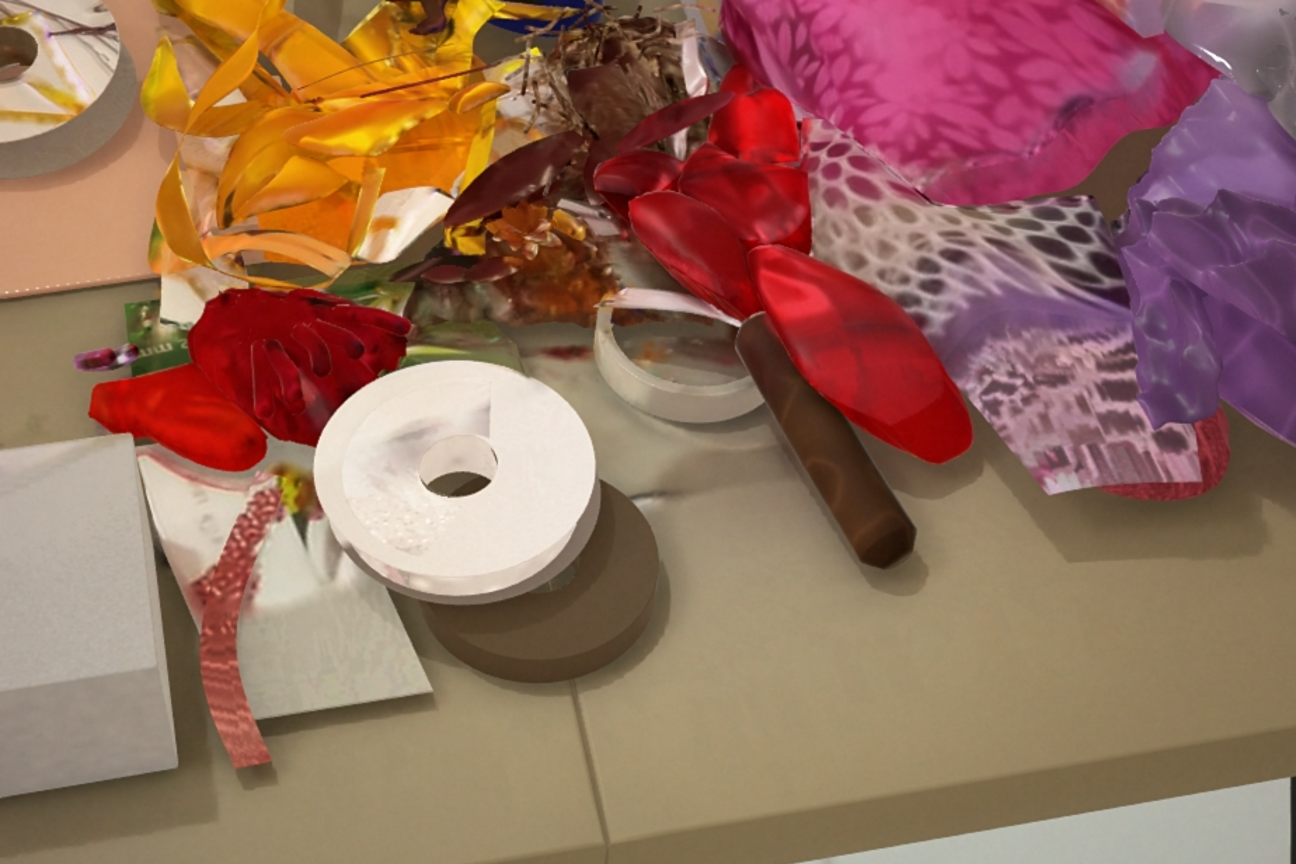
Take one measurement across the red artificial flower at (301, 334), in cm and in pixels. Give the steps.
Actual size ≈ 6.7 cm
Opposite edges: (233, 402), (340, 296)
Apparent size = √((340 − 233)² + (402 − 296)²) = 151 px
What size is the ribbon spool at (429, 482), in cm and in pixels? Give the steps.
Actual size ≈ 11.5 cm
Opposite edges: (314, 482), (599, 482)
Apparent size = 599 − 314 = 285 px
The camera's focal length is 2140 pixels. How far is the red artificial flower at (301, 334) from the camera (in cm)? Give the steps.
Distance = focal length × actual size ÷ apparent size = 2140 × 6.7 ÷ 151 = 95.0 cm
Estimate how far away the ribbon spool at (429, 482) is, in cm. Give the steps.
Distance = focal length × actual size ÷ apparent size = 2140 × 11.5 ÷ 285 = 86.4 cm
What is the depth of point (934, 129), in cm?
99.1
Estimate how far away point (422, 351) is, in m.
0.961
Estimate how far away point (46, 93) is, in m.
1.003
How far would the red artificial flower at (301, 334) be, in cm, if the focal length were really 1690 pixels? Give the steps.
Distance = focal length × actual size ÷ apparent size = 1690 × 6.7 ÷ 151 = 75.0 cm
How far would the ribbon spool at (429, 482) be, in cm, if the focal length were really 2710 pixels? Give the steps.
Distance = focal length × actual size ÷ apparent size = 2710 × 11.5 ÷ 285 = 109.4 cm
